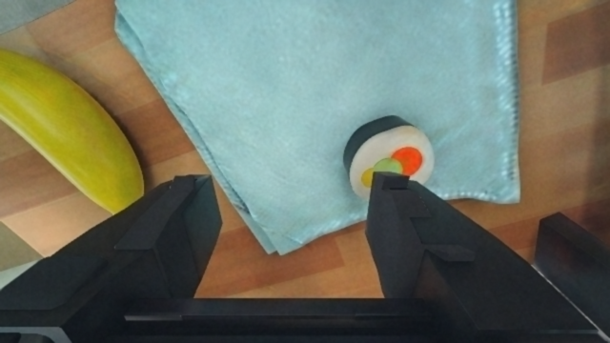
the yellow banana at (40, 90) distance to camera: 10 centimeters.
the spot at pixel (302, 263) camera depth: 17 centimeters.
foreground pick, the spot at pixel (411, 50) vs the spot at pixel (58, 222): The spot at pixel (411, 50).
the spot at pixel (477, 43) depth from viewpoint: 10 centimeters.
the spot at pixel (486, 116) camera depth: 11 centimeters.
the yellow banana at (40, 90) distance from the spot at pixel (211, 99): 7 centimeters.
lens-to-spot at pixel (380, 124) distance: 11 centimeters.
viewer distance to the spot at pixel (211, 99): 11 centimeters.
